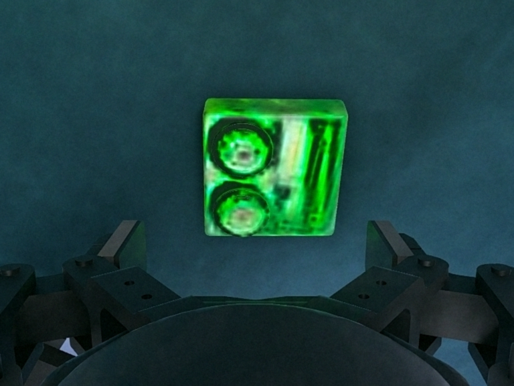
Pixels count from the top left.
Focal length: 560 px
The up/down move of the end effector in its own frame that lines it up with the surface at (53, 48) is 6.8 centimeters up.
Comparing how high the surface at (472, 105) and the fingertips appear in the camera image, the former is higher.
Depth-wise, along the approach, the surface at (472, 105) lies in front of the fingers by 6.3 centimeters.
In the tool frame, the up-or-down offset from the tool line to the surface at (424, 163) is 1.4 centimeters up.
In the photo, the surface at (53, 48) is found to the left of the gripper.
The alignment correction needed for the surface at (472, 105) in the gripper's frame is 9.9 centimeters right and 4.3 centimeters up.
